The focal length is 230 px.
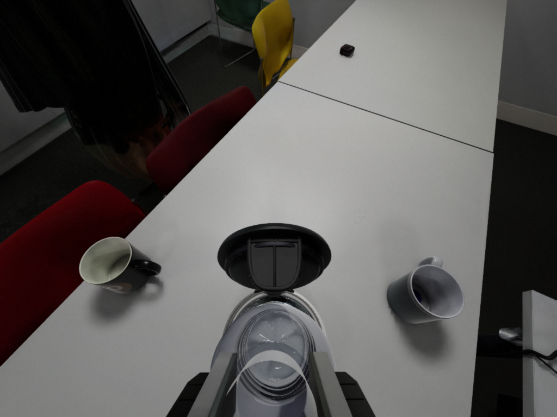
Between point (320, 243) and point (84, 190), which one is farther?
point (84, 190)

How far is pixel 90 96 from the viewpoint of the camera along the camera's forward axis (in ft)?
2.51

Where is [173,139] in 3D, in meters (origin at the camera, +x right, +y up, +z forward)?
(-0.312, 0.204, 0.687)

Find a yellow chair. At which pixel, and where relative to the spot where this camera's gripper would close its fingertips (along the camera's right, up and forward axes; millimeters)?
(266, 35), offset (-62, 973, 1143)

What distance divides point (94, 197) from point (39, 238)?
5.63 inches

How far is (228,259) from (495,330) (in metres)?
1.51

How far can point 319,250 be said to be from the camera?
0.698 feet

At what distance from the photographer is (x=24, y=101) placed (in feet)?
2.31

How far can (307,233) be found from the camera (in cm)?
19.4

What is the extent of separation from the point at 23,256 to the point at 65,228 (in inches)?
3.76

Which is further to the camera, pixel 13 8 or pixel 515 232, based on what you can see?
pixel 515 232

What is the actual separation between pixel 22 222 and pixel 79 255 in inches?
47.55

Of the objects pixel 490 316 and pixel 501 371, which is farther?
pixel 490 316

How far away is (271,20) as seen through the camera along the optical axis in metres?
1.21

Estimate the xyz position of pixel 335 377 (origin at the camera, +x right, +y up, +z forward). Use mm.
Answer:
(16, -47, 64)

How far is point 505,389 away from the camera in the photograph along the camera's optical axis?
0.99 metres

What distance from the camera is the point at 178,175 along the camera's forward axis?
70.0 cm

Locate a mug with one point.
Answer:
(434, 295)

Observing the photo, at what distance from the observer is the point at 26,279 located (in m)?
0.54
